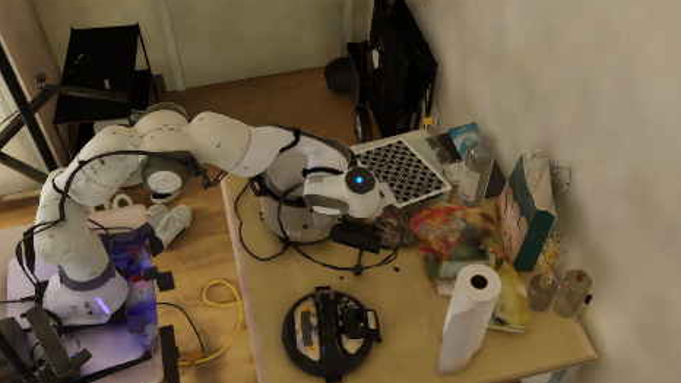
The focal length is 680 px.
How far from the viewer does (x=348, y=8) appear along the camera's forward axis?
139.84 inches

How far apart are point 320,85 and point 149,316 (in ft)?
7.051

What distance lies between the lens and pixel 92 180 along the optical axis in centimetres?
141.9

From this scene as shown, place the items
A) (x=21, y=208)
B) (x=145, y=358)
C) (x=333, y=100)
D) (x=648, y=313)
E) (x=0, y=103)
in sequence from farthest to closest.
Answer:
(x=333, y=100) → (x=21, y=208) → (x=0, y=103) → (x=145, y=358) → (x=648, y=313)

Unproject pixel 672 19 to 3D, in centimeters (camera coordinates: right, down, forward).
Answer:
(65.0, -33.5, 135.5)

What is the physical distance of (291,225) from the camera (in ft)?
6.346

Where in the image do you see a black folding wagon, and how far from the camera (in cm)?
(393, 89), 289.2 cm

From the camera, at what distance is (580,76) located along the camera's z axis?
5.616ft

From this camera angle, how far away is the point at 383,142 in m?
2.320

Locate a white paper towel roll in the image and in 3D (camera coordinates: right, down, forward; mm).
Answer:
(471,315), at (309, 293, 1602)

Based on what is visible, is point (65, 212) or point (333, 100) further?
point (333, 100)

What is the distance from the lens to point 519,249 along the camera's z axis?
191.2 cm

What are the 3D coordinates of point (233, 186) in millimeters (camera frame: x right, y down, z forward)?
(-349, -16, 2189)

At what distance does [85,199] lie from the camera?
145.5 cm

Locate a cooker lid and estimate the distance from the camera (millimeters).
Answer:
(345, 338), 1780 millimeters

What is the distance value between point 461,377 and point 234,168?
0.821 metres

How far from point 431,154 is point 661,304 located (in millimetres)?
925

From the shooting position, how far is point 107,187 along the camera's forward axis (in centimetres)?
144.2

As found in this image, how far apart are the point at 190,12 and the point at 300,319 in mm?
2046

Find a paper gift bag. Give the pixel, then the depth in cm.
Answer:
[518, 222], 192.5 cm

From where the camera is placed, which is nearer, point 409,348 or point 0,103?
point 409,348
